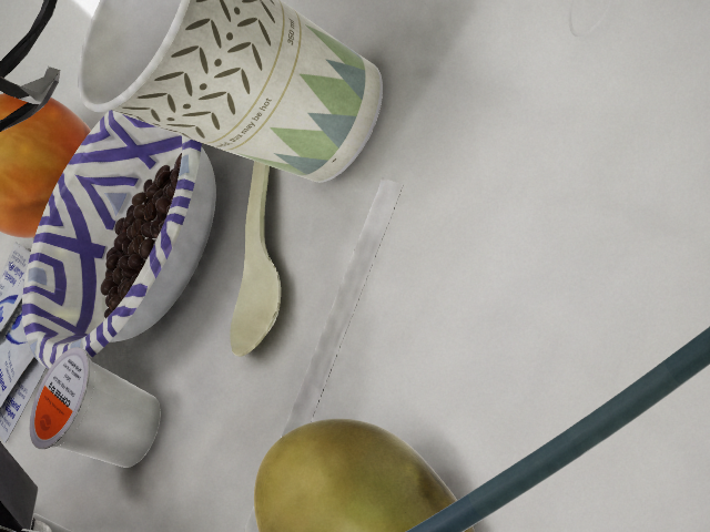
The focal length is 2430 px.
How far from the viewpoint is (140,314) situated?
1146 mm

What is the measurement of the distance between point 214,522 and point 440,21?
0.788 ft

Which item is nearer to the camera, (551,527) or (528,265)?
(551,527)

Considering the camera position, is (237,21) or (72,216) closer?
(237,21)

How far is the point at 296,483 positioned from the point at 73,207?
1.251 ft

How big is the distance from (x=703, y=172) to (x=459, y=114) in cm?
17.5

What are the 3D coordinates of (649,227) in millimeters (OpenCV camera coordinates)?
(107, -14, 881)

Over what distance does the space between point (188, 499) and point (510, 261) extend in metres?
0.218

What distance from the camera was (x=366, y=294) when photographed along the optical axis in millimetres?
1024

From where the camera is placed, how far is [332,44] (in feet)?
3.506

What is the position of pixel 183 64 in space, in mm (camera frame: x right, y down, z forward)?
(-72, -84, 1017)

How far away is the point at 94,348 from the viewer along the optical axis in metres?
1.135

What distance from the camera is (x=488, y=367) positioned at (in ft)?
3.050

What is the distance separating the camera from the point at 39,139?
1.276m

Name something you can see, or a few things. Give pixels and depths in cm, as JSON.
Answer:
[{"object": "wrapped straw", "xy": [342, 307], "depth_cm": 103.3}, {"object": "coffee pod", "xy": [131, 420], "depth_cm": 111.7}, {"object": "upright paper cup", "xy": [142, 55], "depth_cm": 108.8}]

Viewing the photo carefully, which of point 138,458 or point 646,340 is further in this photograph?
point 138,458

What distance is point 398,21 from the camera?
3.591 feet

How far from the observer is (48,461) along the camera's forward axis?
1210mm
